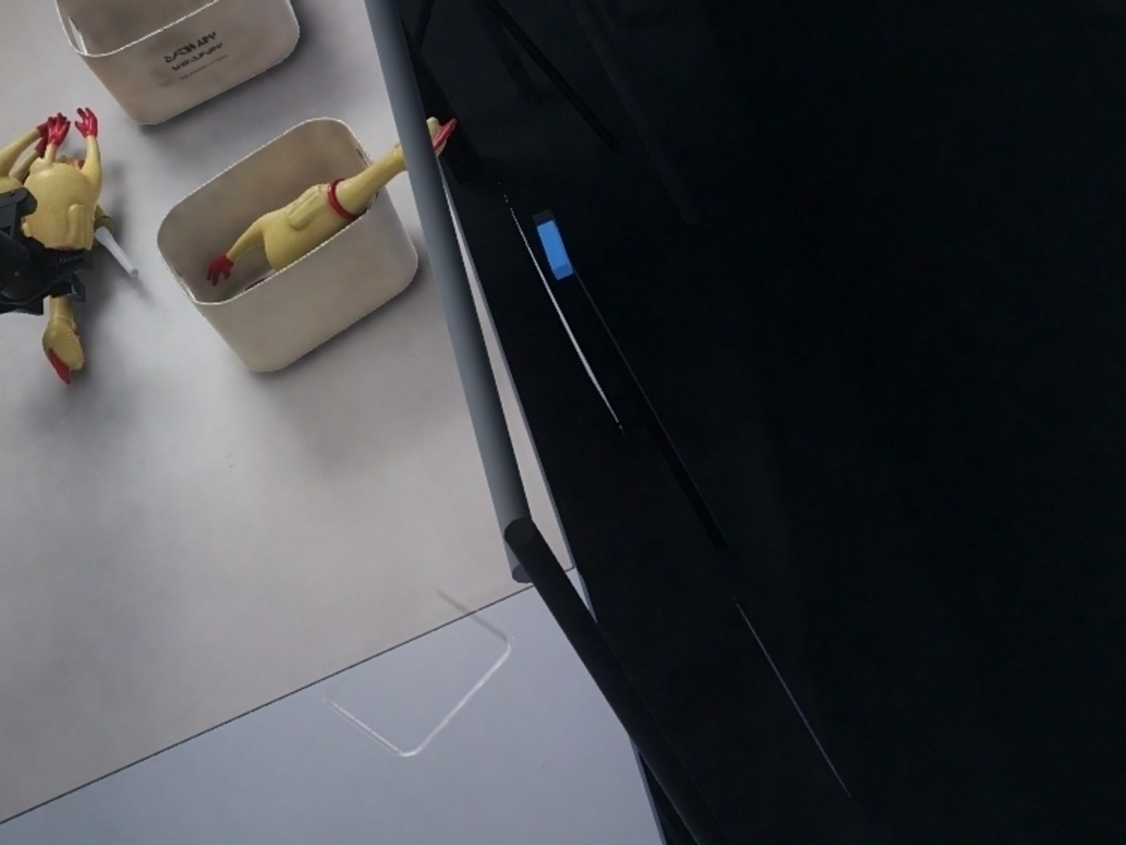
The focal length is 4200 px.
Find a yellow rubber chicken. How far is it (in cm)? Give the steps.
Pixel: (74, 209)
Endpoints: (27, 177), (103, 179)
Size in pixels = √((103 - 27)² + (179 - 177)²) = 76 px
Physical size ≈ 8.8 cm
Distance from the camera = focal length × physical size / size in pixels = 4200 × 8.8 / 76 = 486.3 cm
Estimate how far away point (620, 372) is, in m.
4.893
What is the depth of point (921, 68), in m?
5.505
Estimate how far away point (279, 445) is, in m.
4.512
